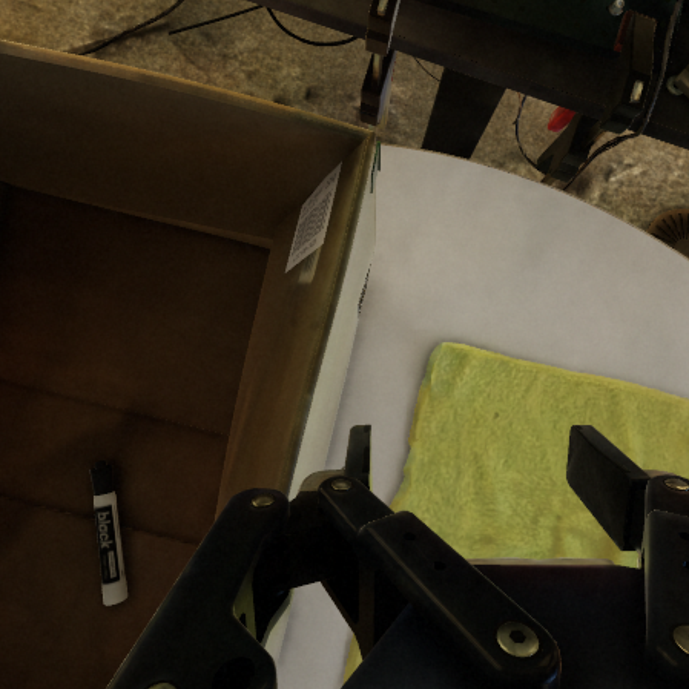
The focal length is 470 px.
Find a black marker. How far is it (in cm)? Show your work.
Location: (109, 513)
Edge pixels: (105, 494), (116, 604)
Span in pixels = √((116 - 105)² + (604 - 494)²) = 111 px
Actual span ≈ 9.2 cm
Distance from the camera = focal length × actual span / span in pixels = 470 × 9.2 / 111 = 39.0 cm
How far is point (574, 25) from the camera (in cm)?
43.2
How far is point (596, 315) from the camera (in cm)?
46.8
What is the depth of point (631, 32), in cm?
41.0
